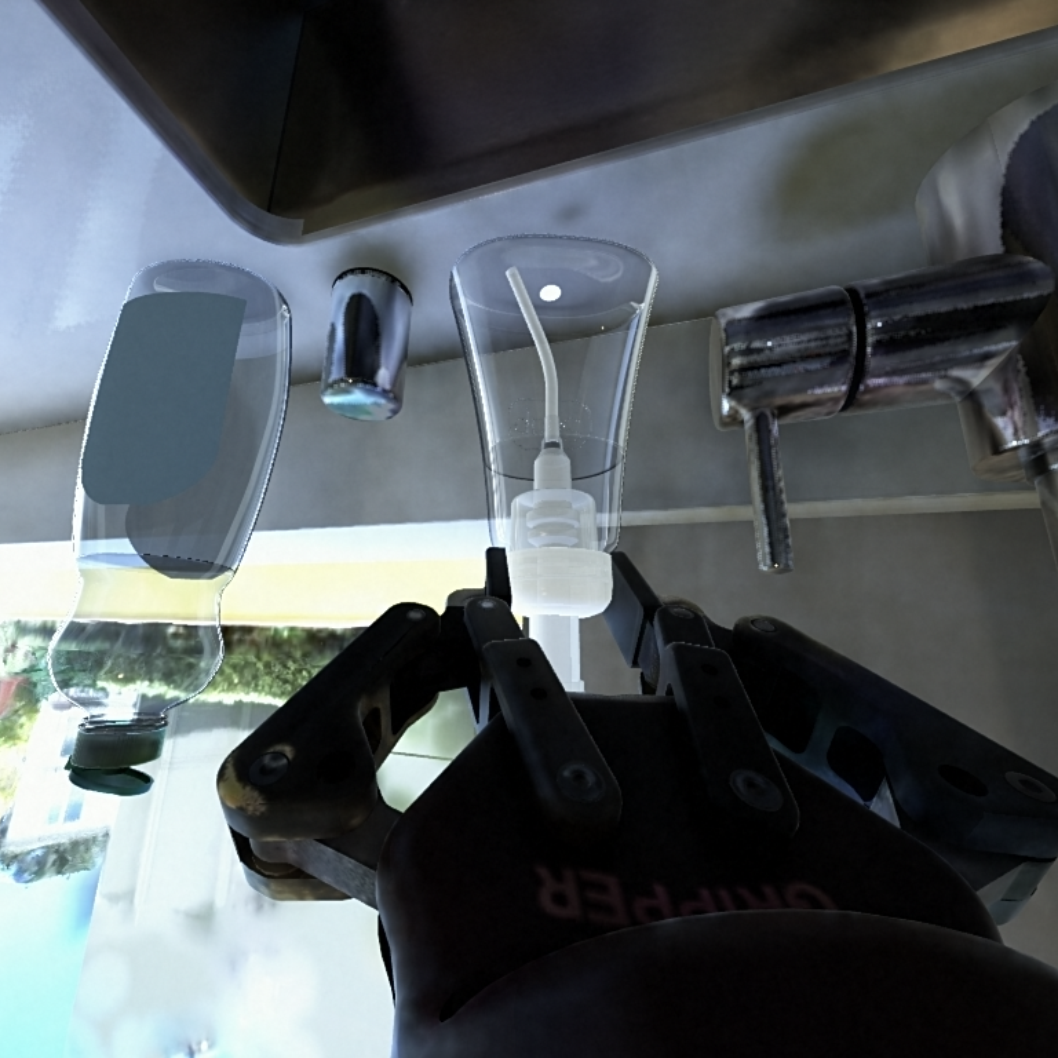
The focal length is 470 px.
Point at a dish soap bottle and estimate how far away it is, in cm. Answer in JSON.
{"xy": [171, 502], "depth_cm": 18.8}
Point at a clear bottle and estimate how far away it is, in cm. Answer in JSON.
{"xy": [550, 317], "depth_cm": 16.1}
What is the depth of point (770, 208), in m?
0.185
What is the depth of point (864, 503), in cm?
20.6
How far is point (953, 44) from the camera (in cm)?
14.1
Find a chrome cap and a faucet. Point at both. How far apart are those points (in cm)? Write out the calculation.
Chrome cap: pixel (356, 358), depth ≈ 21.0 cm
Faucet: pixel (1028, 265), depth ≈ 13.6 cm
Offset across the image ≈ 21.1 cm
Depth offset = 21.0 − 13.6 = 7.4 cm
Straight-line distance = √(offset across the image² + depth offset²) = √(21.1² + 7.4²) = 22.4 cm
